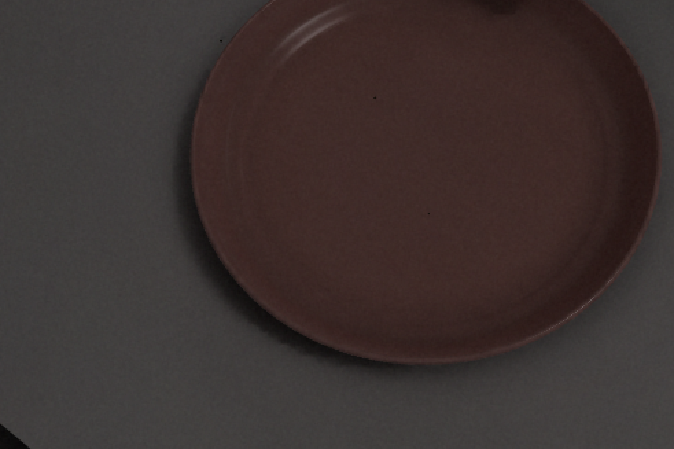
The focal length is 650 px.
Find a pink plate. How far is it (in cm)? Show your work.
Position in the image: (512, 184)
Edge pixels: (189, 156), (661, 156)
Span in the image = 661 - 189 = 472 px
True span ≈ 20.2 cm
Distance = focal length · true span / span in the image = 650 · 20.2 / 472 = 27.8 cm
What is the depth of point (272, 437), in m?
0.25
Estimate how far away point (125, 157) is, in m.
0.31
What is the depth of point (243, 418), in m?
0.26
